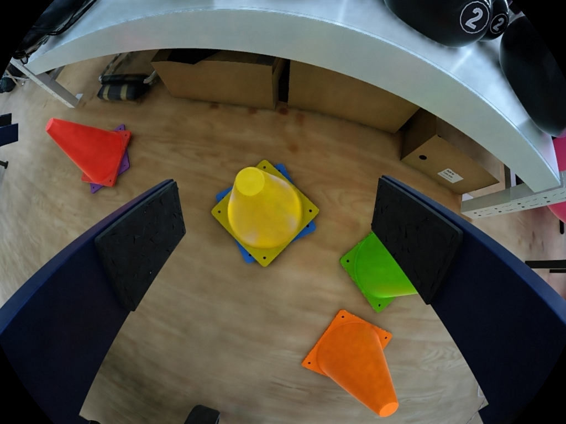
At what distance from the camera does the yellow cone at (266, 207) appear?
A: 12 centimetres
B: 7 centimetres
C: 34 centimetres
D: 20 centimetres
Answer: D
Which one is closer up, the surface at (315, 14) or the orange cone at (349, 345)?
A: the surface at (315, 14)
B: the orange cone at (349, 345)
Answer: A
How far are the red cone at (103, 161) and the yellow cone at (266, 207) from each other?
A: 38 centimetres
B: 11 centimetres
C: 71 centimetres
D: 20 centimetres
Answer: A
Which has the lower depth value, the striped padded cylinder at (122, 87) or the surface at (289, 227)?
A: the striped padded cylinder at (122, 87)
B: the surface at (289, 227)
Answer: B
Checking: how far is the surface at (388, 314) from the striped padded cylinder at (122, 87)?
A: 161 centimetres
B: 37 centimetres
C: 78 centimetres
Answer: C
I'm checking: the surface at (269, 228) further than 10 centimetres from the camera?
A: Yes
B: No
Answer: A
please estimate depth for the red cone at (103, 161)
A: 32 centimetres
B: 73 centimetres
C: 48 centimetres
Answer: A
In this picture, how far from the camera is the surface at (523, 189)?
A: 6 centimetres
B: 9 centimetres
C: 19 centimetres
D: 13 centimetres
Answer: C
